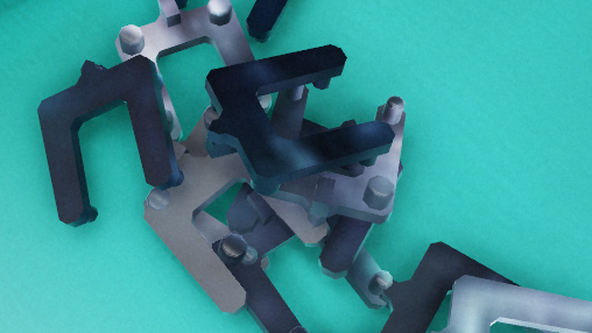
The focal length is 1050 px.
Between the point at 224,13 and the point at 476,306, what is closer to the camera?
the point at 476,306

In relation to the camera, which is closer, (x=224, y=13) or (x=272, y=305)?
(x=272, y=305)

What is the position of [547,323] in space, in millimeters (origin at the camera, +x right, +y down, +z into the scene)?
(37, 23, 159)

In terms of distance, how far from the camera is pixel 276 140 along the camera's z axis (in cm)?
15.7

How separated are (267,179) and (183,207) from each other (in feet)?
0.08

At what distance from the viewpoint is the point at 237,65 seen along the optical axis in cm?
16.5

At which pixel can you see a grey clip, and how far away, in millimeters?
[197,25], 189 millimeters

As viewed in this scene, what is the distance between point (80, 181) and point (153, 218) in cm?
1.4

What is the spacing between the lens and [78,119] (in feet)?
0.57

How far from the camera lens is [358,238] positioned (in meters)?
0.17

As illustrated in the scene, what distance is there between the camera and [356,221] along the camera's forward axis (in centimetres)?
16.9

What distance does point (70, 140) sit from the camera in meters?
0.17

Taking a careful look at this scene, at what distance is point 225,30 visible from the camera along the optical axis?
0.19 metres

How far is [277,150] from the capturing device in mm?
155

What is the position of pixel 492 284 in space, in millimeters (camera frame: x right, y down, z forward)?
(30, 18, 161)

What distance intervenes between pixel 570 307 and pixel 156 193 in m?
0.07

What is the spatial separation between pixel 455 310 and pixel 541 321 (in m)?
0.01
